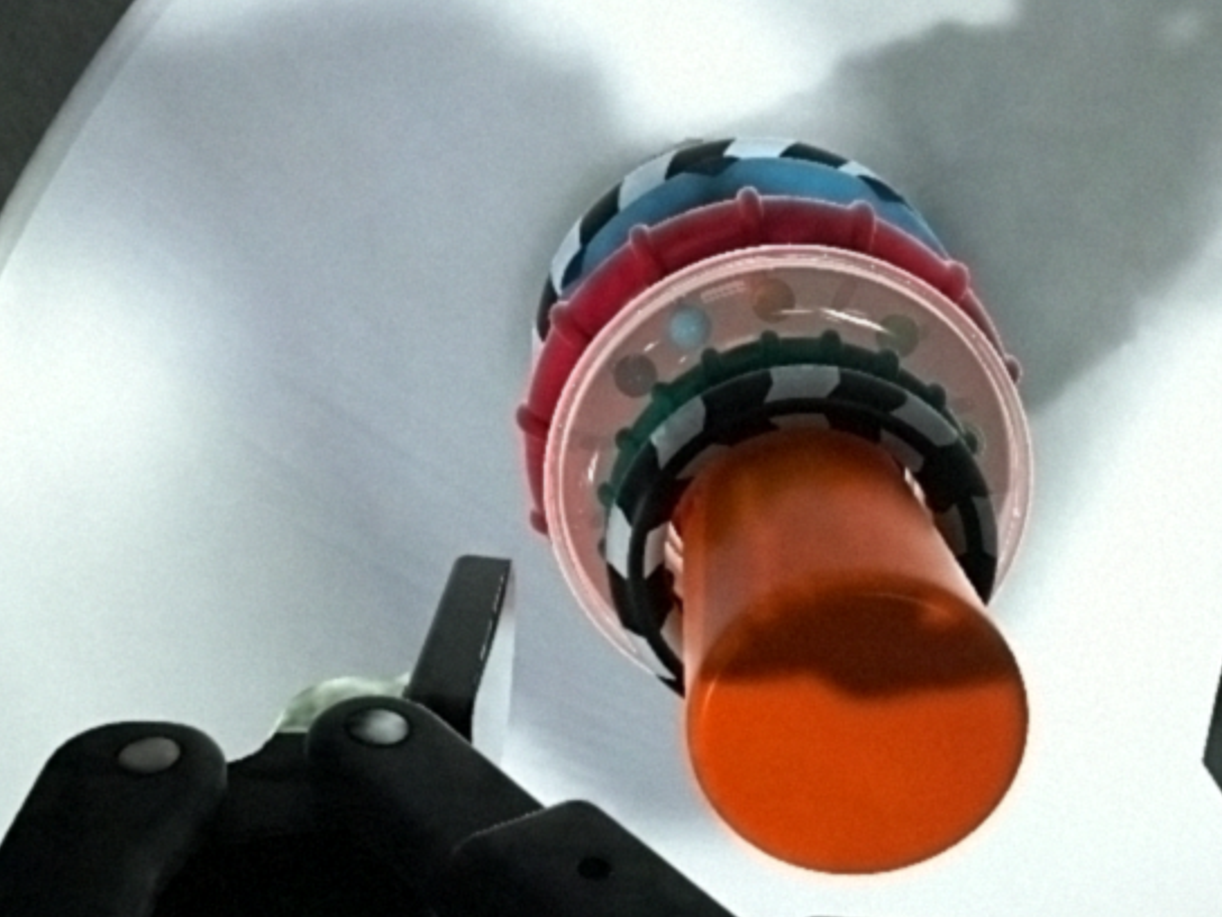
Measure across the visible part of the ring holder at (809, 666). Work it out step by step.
Physical size ≈ 3.8 cm
Edge pixels: (685, 654), (1008, 646)
Size in pixels = sqrt((1008 - 685)^2 + (654 - 646)^2) = 323 px
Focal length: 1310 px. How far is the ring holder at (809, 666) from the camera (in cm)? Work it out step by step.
Distance = focal length * physical size / size in pixels = 1310 * 3.8 / 323 = 15.4 cm
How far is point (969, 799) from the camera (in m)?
0.16
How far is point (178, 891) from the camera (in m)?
0.11
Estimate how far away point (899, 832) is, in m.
0.16
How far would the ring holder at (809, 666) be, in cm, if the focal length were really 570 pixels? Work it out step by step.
Distance = focal length * physical size / size in pixels = 570 * 3.8 / 323 = 6.7 cm
